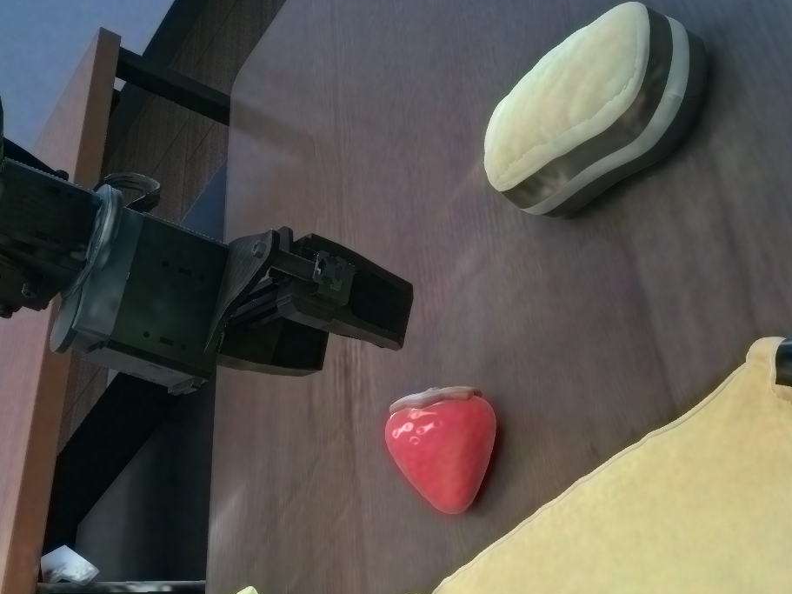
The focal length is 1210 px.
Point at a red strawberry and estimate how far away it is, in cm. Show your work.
Position in the image: (454, 469)
Edge pixels: (426, 498), (450, 387)
Size in the image = √((450 − 426)² + (498 − 387)²) = 114 px
Real size ≈ 4.3 cm
Distance = focal length × real size ÷ size in the image = 1210 × 4.3 ÷ 114 = 45.6 cm
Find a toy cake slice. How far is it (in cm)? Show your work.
Position in the image: (561, 154)
Edge pixels: (487, 177), (703, 42)
Size in the image = √((703 − 487)² + (177 − 42)²) = 255 px
Real size ≈ 9.3 cm
Distance = focal length × real size ÷ size in the image = 1210 × 9.3 ÷ 255 = 44.1 cm
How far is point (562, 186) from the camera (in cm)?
44.1
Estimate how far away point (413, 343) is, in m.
0.543
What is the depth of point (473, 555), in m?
0.448
